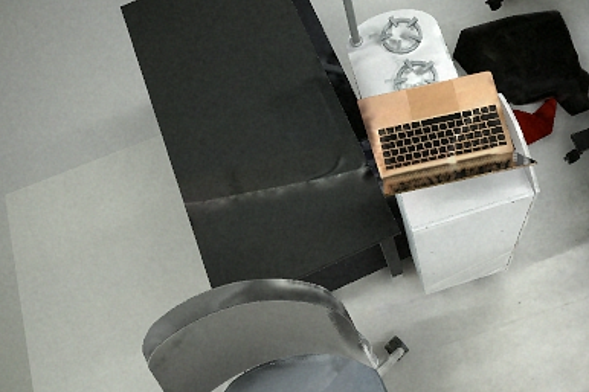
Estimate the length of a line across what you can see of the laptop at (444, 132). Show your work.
Physical size ≈ 30.8 cm
Edge pixels: (372, 148), (504, 119)
Size in the image = sqrt((504 - 372)^2 + (148 - 119)^2) = 135 px
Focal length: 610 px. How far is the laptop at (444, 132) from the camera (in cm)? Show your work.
Distance from the camera = focal length * physical size / size in the image = 610 * 30.8 / 135 = 139.2 cm
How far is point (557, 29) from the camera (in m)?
2.356
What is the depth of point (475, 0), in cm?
252.9
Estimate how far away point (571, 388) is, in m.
1.945
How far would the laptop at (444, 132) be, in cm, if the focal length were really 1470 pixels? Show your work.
Distance from the camera = focal length * physical size / size in the image = 1470 * 30.8 / 135 = 335.4 cm
